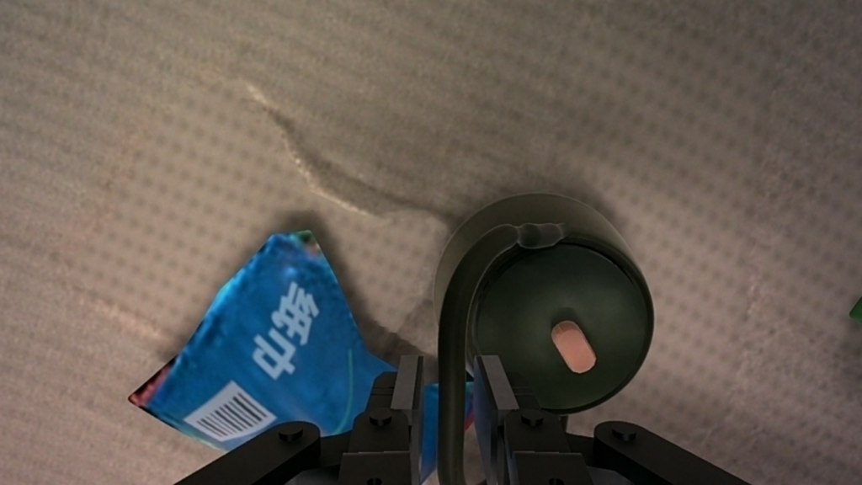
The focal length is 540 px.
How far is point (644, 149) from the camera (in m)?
0.263
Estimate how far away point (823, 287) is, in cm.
27.4
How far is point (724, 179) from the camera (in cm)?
26.5
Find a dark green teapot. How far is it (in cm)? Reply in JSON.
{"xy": [582, 300], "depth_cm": 20.4}
